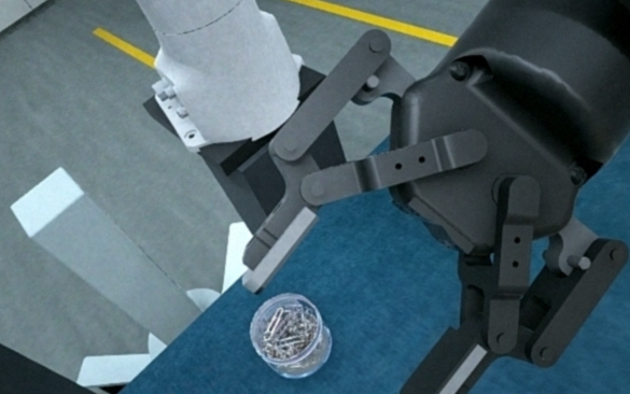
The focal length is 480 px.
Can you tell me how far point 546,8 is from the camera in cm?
17.3

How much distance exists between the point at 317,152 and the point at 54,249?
13.65 inches

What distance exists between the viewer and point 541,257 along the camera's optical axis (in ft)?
1.310

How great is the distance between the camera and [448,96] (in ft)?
0.610

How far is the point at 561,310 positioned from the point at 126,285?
1.986 ft

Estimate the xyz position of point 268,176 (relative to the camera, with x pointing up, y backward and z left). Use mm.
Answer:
(26, -592, 57)

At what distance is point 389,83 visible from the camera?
189 millimetres

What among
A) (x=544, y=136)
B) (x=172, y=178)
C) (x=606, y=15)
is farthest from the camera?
(x=172, y=178)

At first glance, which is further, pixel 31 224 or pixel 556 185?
pixel 31 224

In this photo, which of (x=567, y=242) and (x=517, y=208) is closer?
(x=517, y=208)

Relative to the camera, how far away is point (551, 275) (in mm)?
211

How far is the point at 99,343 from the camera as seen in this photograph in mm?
1364

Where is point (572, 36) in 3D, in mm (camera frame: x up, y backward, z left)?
(53, -167, -85)

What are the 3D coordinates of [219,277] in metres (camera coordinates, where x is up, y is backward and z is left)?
(-0.236, -1.402, 0.282)

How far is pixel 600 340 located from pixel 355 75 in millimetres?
291

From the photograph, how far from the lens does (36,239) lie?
54.8cm

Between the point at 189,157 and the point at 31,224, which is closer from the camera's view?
the point at 31,224

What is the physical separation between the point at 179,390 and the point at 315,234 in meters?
0.187

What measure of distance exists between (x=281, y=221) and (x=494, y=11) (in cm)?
11.1

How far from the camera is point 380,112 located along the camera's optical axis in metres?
1.655

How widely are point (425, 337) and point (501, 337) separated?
202 millimetres

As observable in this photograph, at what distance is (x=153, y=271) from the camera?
694 mm

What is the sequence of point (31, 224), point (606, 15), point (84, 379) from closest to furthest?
point (606, 15), point (31, 224), point (84, 379)
